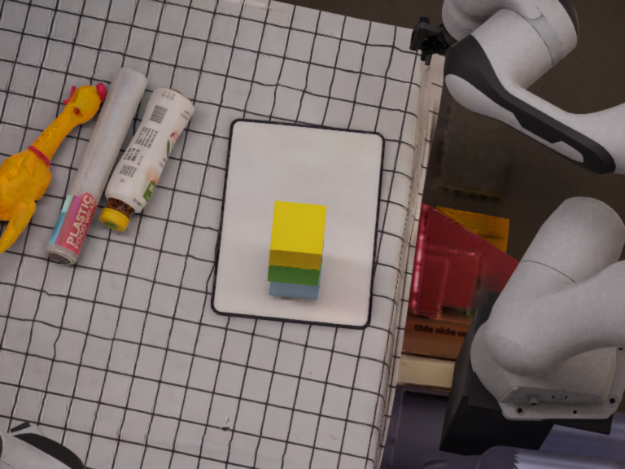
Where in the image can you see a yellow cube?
(295,235)

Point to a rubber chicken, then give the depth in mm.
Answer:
[84,101], 3402 mm

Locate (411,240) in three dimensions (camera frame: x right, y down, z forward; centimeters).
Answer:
(14.5, 0.9, 346.2)

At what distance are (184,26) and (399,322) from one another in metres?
0.545

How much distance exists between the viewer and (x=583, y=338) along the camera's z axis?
2941 millimetres

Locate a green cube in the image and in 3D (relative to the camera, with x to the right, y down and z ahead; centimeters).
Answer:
(311, 278), at (-0.2, 6.2, 326.7)

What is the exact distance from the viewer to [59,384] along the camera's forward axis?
10.845 feet

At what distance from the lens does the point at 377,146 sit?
3.443 metres

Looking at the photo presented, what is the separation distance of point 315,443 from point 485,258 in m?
0.610

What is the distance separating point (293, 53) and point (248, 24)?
0.262 ft

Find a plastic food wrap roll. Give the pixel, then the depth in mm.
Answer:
(98, 152), 3373 mm

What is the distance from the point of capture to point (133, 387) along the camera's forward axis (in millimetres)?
3309

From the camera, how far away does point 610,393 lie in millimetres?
3330

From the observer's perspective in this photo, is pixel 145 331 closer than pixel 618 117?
No

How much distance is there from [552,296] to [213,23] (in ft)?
2.656

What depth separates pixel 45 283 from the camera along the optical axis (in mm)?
3353

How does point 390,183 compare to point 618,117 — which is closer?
point 618,117

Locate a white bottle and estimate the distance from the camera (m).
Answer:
(129, 197), 3.340 m

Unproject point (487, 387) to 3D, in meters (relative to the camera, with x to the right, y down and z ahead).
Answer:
(0.248, 0.217, 3.322)

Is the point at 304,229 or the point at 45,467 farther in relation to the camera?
the point at 304,229

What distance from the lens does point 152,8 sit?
3.497 meters

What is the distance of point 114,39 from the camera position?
3480 mm
